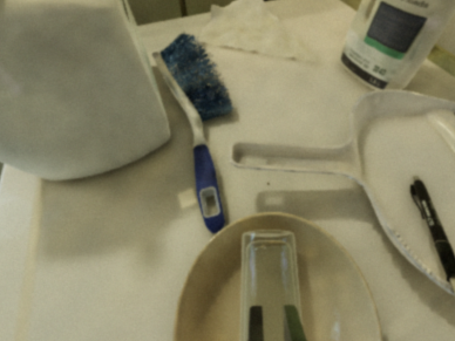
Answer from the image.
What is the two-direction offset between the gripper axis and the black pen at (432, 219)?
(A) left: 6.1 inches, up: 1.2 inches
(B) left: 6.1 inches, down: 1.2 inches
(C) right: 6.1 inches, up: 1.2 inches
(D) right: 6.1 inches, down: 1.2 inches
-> C
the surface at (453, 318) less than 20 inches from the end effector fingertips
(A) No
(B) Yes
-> B
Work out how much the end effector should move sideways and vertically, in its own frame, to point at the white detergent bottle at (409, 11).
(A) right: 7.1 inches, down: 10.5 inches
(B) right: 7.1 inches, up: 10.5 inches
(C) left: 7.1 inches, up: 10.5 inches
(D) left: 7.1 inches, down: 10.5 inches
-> B
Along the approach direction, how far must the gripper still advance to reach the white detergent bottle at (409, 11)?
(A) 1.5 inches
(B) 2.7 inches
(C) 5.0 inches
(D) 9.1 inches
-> C
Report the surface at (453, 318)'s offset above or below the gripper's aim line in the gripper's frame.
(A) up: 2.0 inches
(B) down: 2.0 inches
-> B
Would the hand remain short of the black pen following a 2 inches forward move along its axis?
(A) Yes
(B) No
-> A
